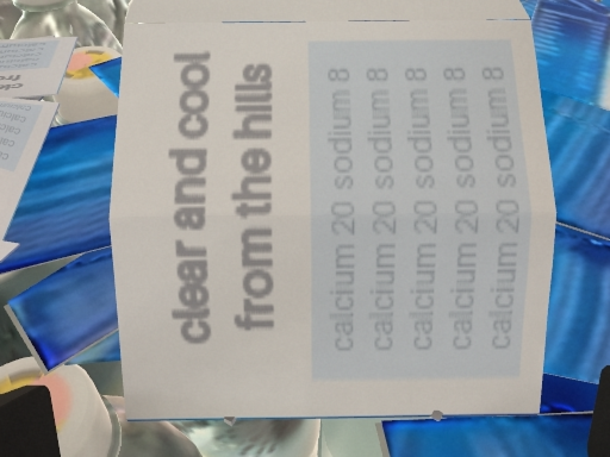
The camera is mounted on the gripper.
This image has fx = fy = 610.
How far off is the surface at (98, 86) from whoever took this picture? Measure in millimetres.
Depth: 205 mm.
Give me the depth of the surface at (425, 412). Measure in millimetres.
Roughly 79 mm.
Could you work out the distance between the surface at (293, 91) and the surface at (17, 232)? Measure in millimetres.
Just about 91 mm.
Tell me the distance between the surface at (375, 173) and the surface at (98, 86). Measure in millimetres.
approx 158 mm
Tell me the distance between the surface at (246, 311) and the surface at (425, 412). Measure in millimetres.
About 27 mm apart.
